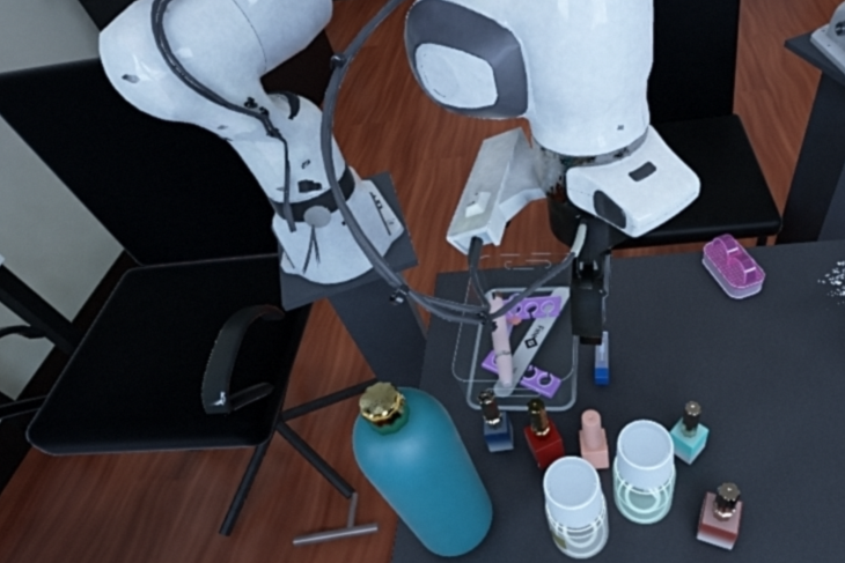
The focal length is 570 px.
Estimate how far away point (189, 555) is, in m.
1.37
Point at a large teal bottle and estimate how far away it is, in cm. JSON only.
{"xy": [441, 479], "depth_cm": 43.0}
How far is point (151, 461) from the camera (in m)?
1.56
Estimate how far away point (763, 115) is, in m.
2.11
